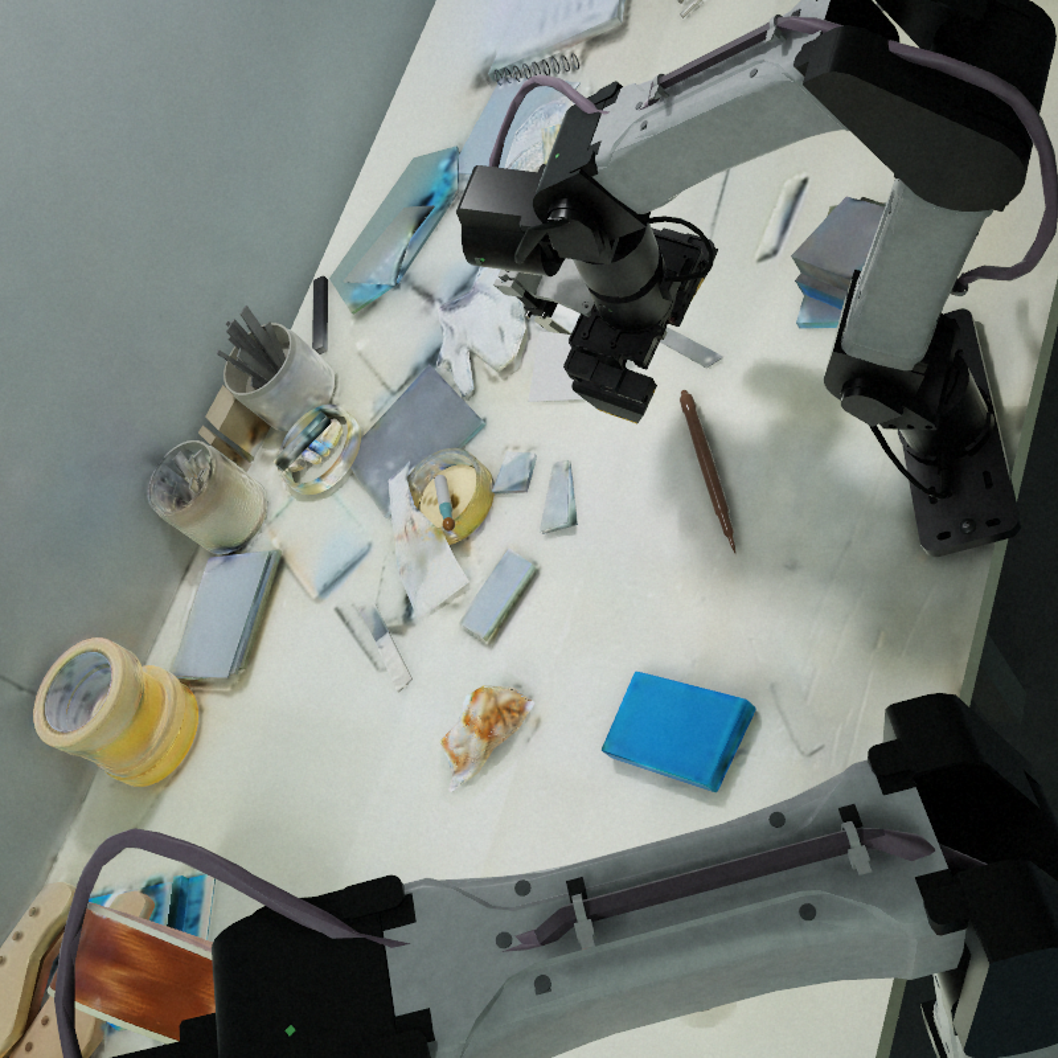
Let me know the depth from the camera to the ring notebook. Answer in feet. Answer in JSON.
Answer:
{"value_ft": 4.9}
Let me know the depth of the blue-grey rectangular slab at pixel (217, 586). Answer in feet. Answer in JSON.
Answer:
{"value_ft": 4.4}
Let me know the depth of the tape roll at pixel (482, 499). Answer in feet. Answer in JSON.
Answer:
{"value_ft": 4.0}
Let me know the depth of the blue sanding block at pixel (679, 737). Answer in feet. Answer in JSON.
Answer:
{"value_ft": 3.4}
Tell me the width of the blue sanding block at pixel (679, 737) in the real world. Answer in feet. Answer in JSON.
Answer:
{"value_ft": 0.2}
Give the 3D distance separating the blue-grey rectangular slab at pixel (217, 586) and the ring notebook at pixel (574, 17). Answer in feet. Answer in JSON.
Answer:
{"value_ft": 2.3}
